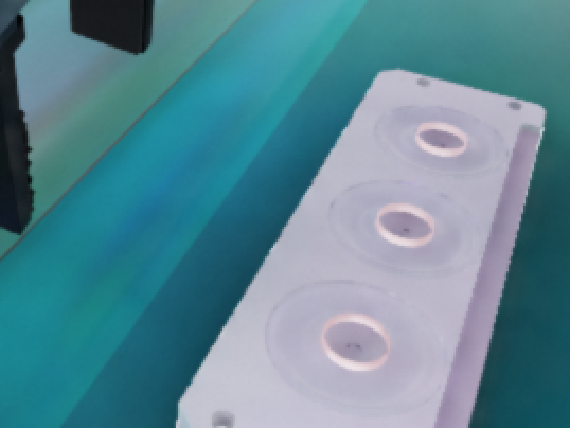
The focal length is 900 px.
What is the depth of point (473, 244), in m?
0.315
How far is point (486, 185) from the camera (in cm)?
34.4
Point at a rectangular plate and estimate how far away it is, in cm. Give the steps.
Position in the image: (386, 361)
Endpoints: (264, 259), (495, 315)
Apparent span = sqrt((495 - 264)^2 + (315 - 259)^2) = 238 px
Physical span ≈ 7.6 cm
Depth = focal length * physical span / apparent span = 900 * 7.6 / 238 = 28.7 cm
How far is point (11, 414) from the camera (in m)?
0.256
